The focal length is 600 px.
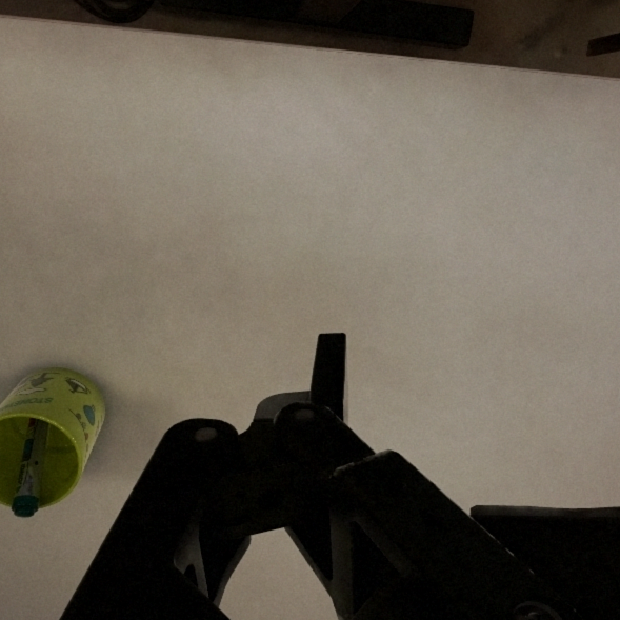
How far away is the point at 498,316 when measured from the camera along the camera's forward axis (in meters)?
0.580

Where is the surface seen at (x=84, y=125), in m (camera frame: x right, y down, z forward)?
(-0.183, -0.150, 0.486)

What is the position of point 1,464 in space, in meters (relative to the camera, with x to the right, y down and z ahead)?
(-0.259, 0.130, 0.499)

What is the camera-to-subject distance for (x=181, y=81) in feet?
1.592

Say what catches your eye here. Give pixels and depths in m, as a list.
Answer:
- marker (27,495): 0.460 m

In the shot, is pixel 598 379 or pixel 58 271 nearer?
pixel 58 271

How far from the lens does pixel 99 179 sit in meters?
0.499

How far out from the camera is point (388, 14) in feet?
3.579

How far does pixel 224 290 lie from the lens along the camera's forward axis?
1.771 ft

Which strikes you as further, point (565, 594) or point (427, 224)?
point (427, 224)

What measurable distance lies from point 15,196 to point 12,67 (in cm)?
10.0

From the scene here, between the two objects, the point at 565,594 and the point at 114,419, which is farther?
the point at 114,419

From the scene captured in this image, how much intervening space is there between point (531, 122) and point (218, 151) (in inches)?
10.77

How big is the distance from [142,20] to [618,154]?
90.7cm

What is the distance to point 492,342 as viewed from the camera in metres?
0.588

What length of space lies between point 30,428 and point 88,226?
177 mm

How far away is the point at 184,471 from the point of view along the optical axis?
100 mm

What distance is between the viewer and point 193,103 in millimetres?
491
